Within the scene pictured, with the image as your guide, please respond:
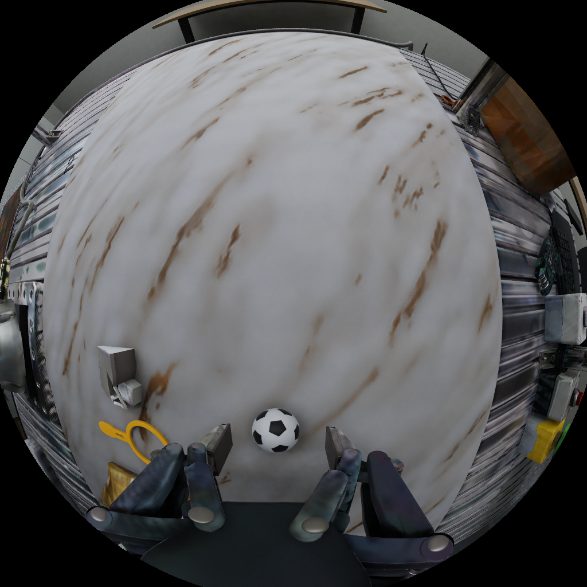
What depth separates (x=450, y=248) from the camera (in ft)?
0.522

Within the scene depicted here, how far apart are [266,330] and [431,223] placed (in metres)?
0.176

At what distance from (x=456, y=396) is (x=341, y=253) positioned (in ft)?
0.599

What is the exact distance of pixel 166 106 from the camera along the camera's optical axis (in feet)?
0.566

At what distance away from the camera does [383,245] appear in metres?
0.158

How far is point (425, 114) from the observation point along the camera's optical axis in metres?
0.175

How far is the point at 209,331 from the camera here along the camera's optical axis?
15.2 cm

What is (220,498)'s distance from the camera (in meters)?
0.062

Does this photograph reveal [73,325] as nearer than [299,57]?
Yes

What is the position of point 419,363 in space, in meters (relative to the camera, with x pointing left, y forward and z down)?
(-0.107, 0.151, 0.059)

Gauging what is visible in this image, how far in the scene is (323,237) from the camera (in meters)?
0.158

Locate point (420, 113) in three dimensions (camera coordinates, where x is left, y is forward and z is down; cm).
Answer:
(-17.2, 17.5, -24.4)

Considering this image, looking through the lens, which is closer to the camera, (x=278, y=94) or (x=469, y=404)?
(x=469, y=404)

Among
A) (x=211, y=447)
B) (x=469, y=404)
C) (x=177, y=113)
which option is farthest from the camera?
(x=177, y=113)

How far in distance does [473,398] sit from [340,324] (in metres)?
0.182

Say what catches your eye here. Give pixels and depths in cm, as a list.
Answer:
- small grey bracket [119,370]: 12.4 cm
- yellow bubble ring [109,428]: 13.7 cm

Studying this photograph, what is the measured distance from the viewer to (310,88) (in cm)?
17.4

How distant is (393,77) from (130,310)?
1.565 ft
